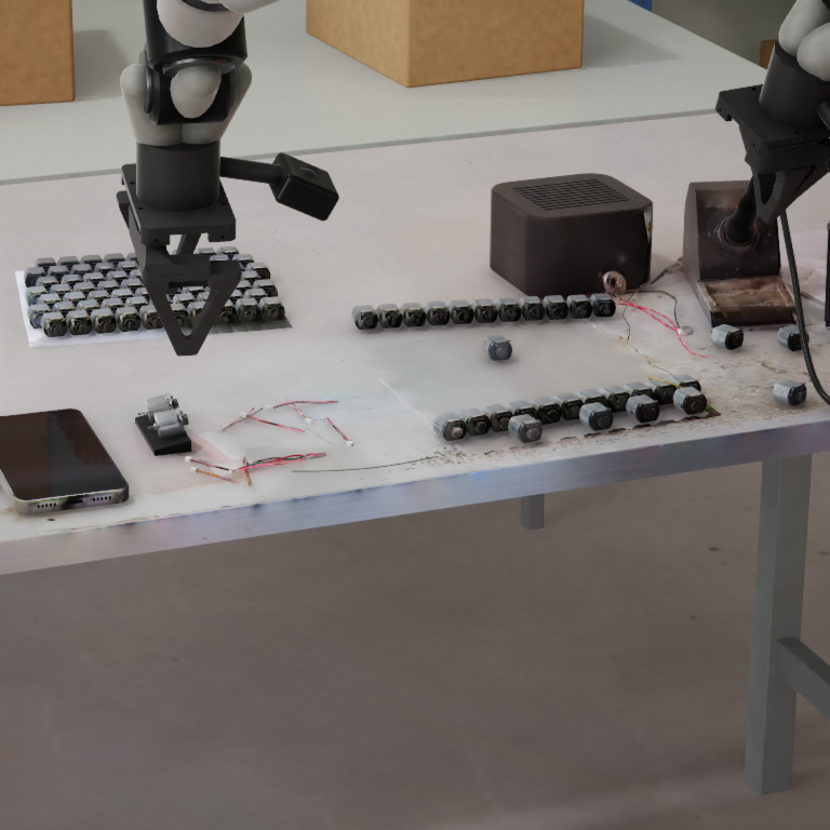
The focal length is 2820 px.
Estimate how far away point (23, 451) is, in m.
2.00
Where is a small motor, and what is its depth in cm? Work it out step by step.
Pixel: (638, 404)
Endpoints: (626, 408), (658, 408)
Apparent size = 658 - 626 = 32 px
Actual size ≈ 2.5 cm
Distance from the camera = focal length × actual size / apparent size = 2820 × 2.5 / 32 = 220.3 cm
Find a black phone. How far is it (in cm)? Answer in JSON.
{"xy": [71, 478], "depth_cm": 196.0}
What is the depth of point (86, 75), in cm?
303.3
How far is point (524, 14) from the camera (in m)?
3.02
